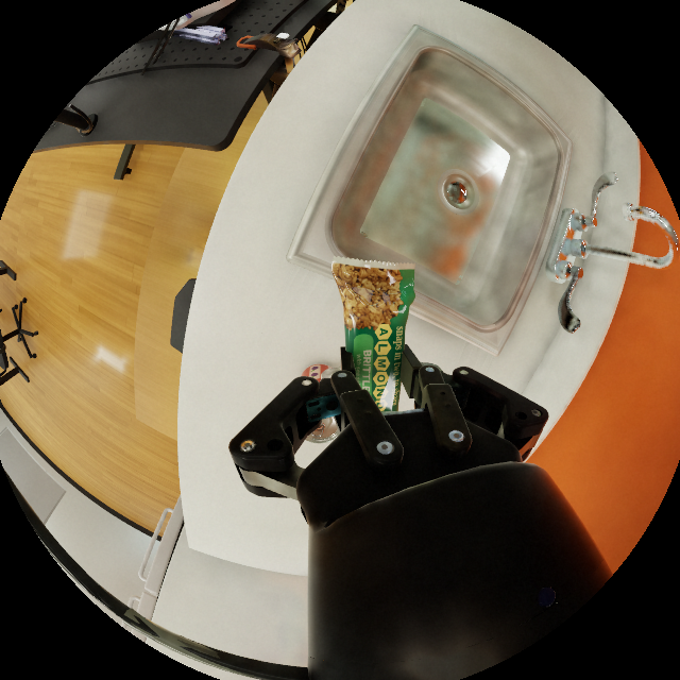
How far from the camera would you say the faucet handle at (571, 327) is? 24.3 cm or so.
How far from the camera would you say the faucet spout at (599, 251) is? 21.0 cm or so.
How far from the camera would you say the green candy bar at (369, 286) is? 15.2 cm or so.
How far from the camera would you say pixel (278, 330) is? 32.7 cm or so.
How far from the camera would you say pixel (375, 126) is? 23.3 cm or so.
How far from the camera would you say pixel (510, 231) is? 36.2 cm or so.
